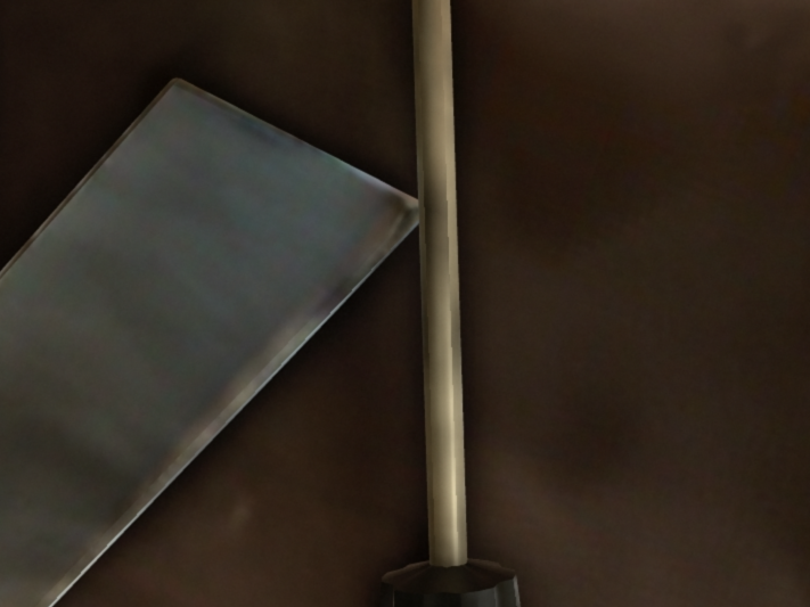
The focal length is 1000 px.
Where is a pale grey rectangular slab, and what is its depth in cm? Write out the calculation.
Location: (195, 216)
Endpoints: (5, 266), (201, 450)
Span in pixels = sqrt((201 - 5)^2 + (450 - 266)^2) = 269 px
Actual span ≈ 2.9 cm
Distance = focal length * actual span / span in pixels = 1000 * 2.9 / 269 = 10.8 cm
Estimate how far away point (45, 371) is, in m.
0.107
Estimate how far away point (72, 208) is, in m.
0.107
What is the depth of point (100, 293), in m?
0.107
